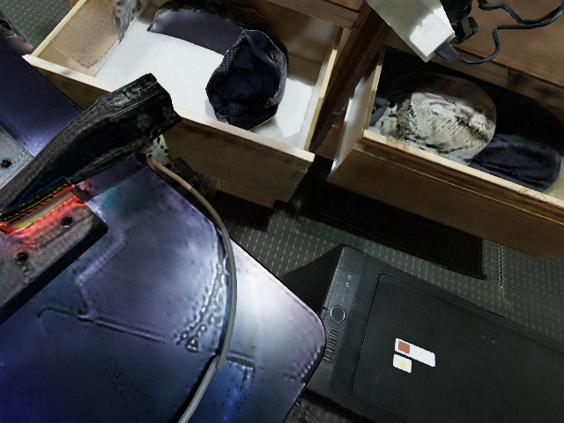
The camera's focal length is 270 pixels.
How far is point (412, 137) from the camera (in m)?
0.718
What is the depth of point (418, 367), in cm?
42.2
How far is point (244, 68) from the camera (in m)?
0.637
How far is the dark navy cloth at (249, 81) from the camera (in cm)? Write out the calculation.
Actual span ~ 18.7 cm
Edges: (221, 63), (280, 102)
Span in pixels = sqrt((280 - 221)**2 + (102 - 63)**2) = 71 px
Depth = focal length * actual span / span in pixels = 270 * 18.7 / 71 = 71.1 cm
